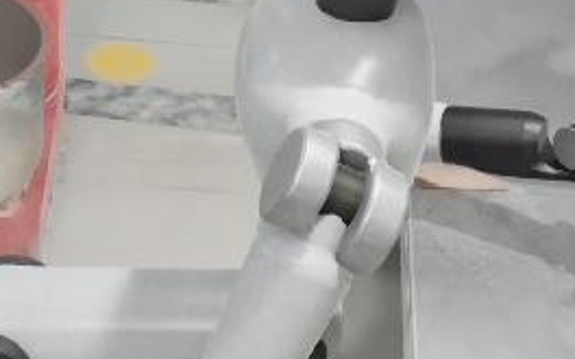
Input: Distance from camera: which is greater, the surface at (199,125) or the surface at (469,260)? Return JSON.
Output: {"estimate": "surface at (199,125)"}
Input: What's the range from the camera to the surface at (94,344) (centimetres)? Return JSON.
Output: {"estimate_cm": 167}
Input: Tell which is farther away: the surface at (552,175) or the surface at (216,98). Return JSON.
Output: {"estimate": "surface at (216,98)"}
Input: Please tell me the depth of the surface at (493,275) as seen from the camera. Report lengths in centimetres. Return JSON.
Output: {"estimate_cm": 182}
Input: the depth at the surface at (565,218) (centimetres)? Return JSON.
Output: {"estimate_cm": 193}
Input: Now find how far the surface at (552,175) is from the surface at (216,98). Report lengths in centimetres. Return JSON.
Output: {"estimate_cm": 180}
